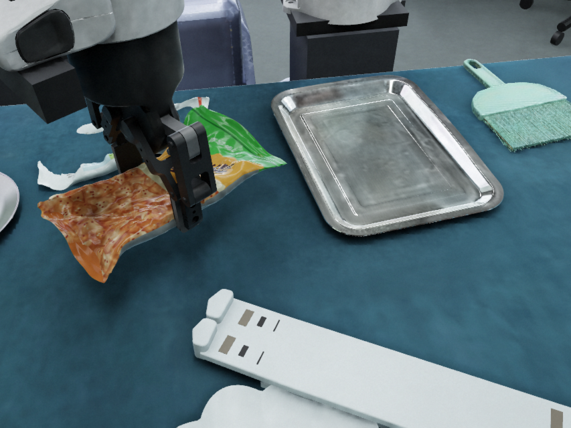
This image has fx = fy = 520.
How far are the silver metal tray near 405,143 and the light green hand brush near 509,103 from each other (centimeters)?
About 14.9 cm.
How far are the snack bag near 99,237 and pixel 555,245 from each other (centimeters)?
About 39.7 cm.
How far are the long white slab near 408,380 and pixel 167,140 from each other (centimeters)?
About 23.4 cm.
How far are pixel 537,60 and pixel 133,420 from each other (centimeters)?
About 67.1 cm.
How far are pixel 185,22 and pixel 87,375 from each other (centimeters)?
About 58.0 cm.
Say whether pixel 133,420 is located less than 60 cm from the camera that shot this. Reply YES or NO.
YES.
